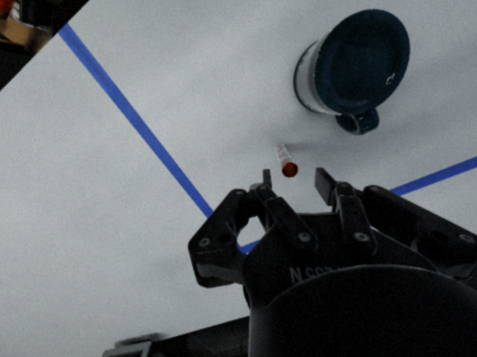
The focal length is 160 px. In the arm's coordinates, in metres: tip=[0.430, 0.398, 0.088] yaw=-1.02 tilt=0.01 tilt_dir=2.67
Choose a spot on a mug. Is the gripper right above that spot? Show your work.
Mug: at (323, 74)
Where the gripper would land: (290, 173)
Offset right in the image ≈ 0.035 m
Offset up in the image ≈ 0.099 m
Image right, in the arm's axes = (cos(yaw), sin(yaw)) = (cos(-1.02), sin(-1.02)) = (0.523, -0.852)
Image up, in the arm's axes = (-sin(yaw), cos(yaw)) = (0.852, 0.523)
Move = offset right × image right + offset up × image up = 0.035 × (0.523, -0.852) + 0.099 × (0.852, 0.523) = (0.103, 0.022) m
Goal = tip + move = (0.430, 0.398) + (0.103, 0.022) = (0.533, 0.420) m
Length of the move = √(0.103² + 0.022²) = 0.105 m
Lined up (within 0.02 m)? 0.105 ≥ 0.02, so no
